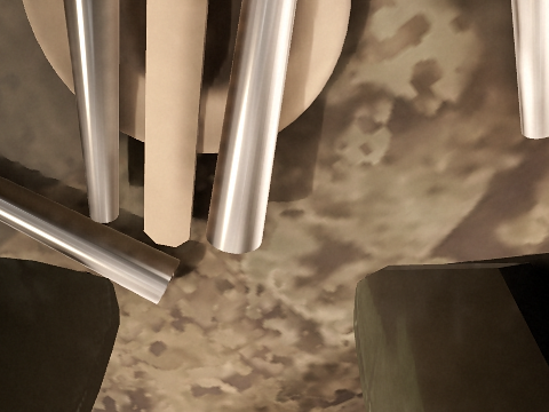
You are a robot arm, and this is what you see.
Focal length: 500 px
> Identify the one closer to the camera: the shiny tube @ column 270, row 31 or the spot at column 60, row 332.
The spot at column 60, row 332, I think.
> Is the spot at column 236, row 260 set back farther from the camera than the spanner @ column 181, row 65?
yep
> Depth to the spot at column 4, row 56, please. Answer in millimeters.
Close to 179 mm.
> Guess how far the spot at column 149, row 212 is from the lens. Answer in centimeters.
Roughly 19.0 cm from the viewpoint.
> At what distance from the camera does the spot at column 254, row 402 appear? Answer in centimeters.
That's 26.7 cm.
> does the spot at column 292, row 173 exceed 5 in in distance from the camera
yep
